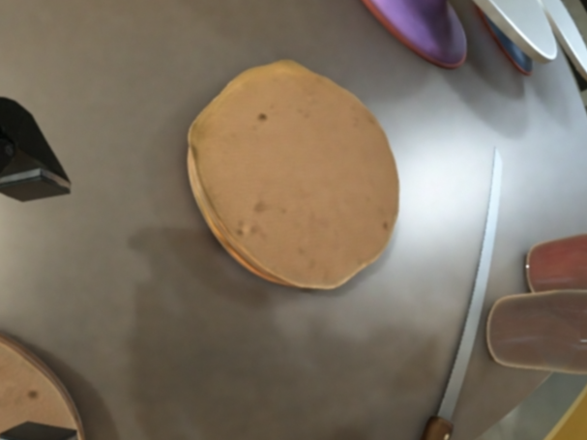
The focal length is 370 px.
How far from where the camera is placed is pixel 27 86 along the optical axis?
19.2 centimetres

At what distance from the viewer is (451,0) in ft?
1.71

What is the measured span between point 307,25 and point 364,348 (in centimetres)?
29.1

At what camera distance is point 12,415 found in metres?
0.13

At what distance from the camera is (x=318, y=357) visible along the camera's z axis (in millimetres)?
255

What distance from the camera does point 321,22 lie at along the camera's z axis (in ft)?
1.10

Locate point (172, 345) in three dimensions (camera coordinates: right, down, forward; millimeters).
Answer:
(-72, 76, 207)

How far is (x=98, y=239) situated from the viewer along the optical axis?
0.20 metres

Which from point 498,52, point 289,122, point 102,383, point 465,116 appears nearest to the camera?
point 102,383

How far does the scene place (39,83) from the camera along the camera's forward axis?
197 millimetres

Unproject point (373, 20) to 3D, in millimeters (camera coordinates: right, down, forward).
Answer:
(99, -228, 382)

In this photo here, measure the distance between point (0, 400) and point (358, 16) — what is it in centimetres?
45.6

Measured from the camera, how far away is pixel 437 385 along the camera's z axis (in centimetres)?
31.3

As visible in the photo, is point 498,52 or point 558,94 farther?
point 558,94

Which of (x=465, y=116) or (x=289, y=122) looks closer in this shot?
(x=289, y=122)

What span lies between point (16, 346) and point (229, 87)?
0.21 metres

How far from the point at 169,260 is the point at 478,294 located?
1.033 ft

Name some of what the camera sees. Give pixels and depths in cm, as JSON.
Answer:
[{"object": "bread knife", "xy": [429, 438], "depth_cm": 28.2}, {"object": "brown syrup bottle", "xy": [565, 329], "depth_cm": 26.9}]
